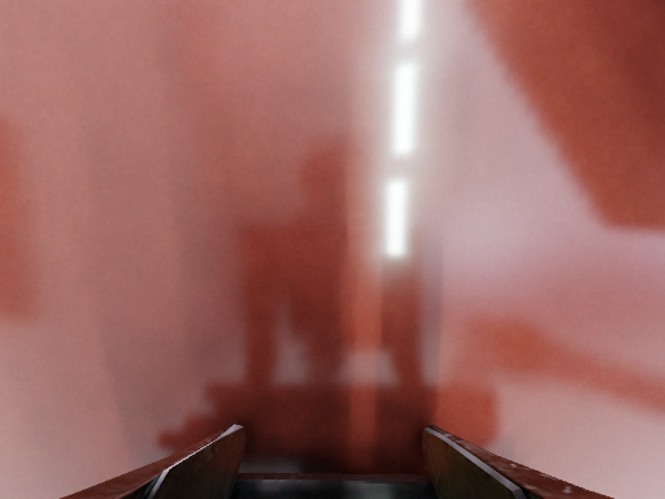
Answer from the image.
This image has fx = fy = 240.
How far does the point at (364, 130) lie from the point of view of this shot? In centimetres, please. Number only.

8.4

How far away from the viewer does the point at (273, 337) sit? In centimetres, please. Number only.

9.9

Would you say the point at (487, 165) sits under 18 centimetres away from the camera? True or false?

True.

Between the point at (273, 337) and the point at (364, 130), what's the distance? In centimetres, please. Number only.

8.8

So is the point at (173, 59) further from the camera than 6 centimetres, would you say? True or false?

True.

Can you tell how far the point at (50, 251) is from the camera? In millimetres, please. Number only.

92

